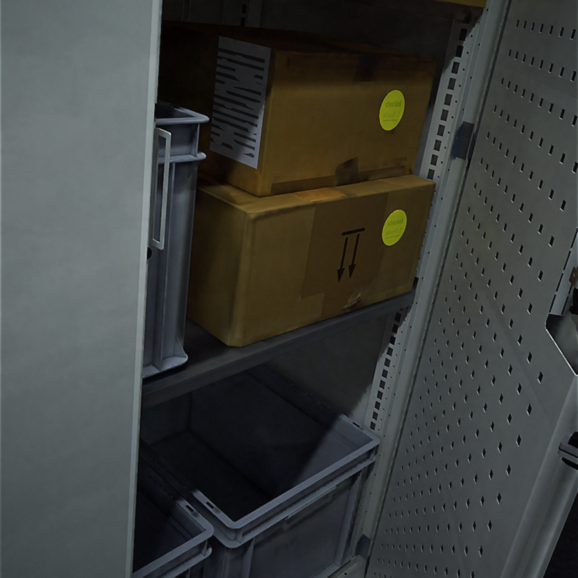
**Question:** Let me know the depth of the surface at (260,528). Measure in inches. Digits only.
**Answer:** 44.8

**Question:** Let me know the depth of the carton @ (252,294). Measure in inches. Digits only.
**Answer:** 35.8

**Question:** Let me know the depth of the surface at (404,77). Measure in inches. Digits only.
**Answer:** 40.5

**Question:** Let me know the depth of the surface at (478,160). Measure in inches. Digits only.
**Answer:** 39.2

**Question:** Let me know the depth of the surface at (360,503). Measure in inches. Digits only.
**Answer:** 56.2

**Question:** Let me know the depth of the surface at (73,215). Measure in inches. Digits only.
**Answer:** 23.7

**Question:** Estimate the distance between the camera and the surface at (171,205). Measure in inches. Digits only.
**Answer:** 29.2

